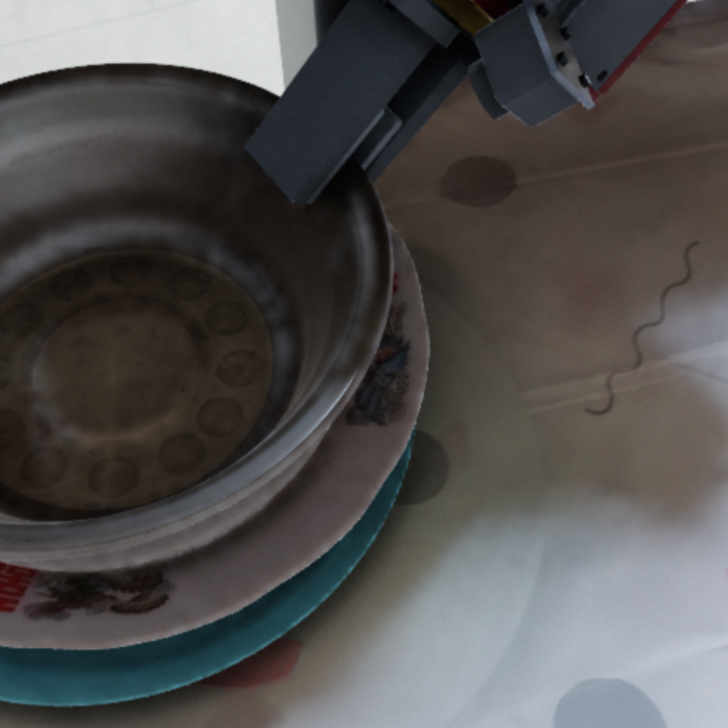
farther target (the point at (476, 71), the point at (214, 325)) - The point at (214, 325).
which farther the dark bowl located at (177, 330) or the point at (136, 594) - The dark bowl located at (177, 330).
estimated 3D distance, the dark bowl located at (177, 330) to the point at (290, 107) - 0.08 m.
